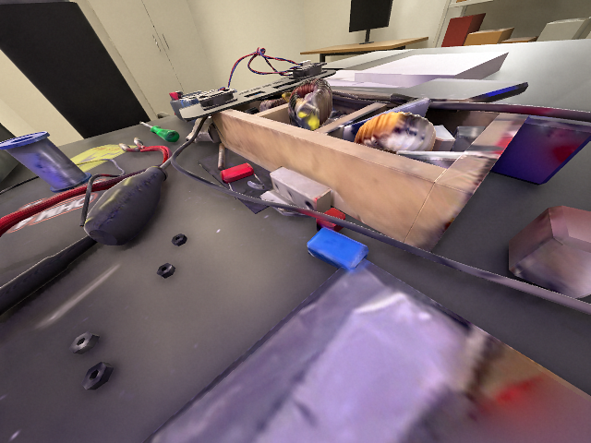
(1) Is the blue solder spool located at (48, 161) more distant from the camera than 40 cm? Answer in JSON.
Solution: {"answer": false}
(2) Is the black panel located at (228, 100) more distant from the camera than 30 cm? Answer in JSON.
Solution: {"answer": false}
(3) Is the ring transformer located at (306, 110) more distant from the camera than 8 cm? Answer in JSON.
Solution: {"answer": true}
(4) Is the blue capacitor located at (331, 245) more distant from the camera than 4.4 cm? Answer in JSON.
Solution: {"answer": true}
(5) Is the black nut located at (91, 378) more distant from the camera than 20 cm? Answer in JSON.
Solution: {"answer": false}
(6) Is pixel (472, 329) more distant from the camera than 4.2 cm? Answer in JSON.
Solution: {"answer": true}
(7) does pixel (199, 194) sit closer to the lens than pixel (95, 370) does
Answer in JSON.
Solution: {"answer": false}
